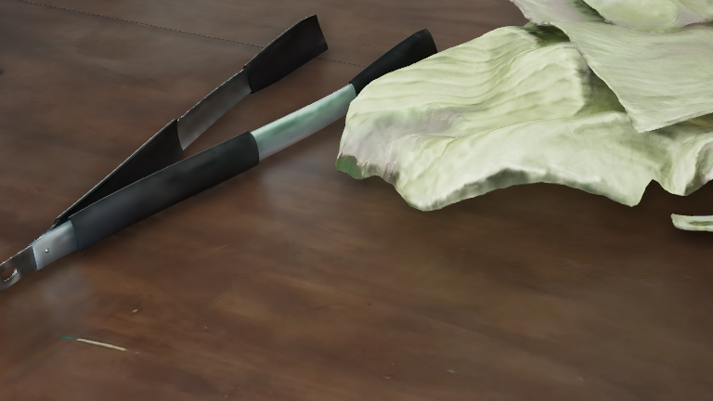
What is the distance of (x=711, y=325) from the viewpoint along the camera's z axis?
1356mm

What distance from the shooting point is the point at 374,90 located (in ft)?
5.076

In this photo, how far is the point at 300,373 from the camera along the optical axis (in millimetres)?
1372

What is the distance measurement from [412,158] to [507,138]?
5.7cm

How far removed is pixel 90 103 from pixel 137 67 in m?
0.053

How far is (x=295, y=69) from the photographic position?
1.708 metres

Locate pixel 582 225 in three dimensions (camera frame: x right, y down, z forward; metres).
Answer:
(0.115, 0.012, 1.470)

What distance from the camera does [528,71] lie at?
4.999 feet

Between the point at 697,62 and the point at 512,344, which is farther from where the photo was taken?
the point at 697,62

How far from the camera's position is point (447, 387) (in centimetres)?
133.9

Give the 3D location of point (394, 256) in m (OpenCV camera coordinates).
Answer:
(0.019, 0.028, 1.469)

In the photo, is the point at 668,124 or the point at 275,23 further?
the point at 275,23

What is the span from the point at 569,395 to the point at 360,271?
18.0 cm

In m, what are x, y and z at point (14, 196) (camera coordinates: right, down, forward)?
(-0.190, -0.002, 1.606)

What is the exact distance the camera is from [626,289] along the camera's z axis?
1401 millimetres

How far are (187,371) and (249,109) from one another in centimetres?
31.0

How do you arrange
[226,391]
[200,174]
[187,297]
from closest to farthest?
[226,391] < [187,297] < [200,174]

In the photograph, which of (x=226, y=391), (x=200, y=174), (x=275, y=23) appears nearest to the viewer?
(x=226, y=391)

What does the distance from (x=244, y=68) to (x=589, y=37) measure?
9.28 inches

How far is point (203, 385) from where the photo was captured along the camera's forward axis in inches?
54.14

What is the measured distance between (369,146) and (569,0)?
0.169 metres

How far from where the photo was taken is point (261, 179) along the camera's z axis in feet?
5.176

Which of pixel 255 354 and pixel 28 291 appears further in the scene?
pixel 28 291
